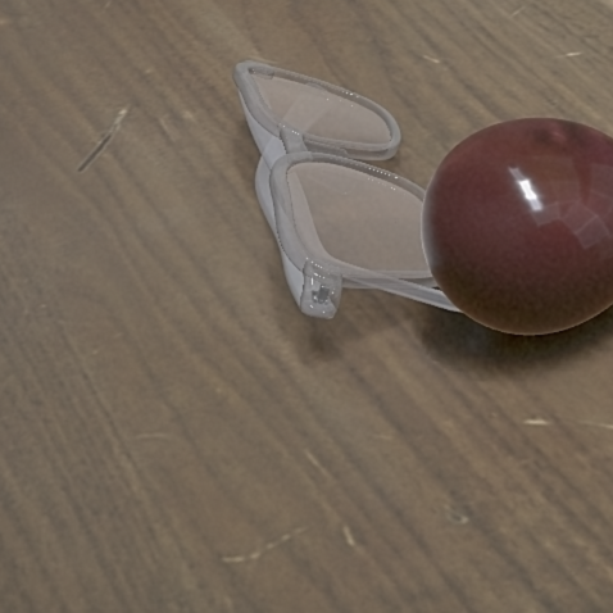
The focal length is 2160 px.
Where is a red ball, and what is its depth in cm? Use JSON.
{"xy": [503, 251], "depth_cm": 50.1}
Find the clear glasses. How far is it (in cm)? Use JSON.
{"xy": [322, 250], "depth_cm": 54.4}
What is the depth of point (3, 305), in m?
0.599
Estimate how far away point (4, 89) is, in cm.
72.7
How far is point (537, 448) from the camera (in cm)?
49.3
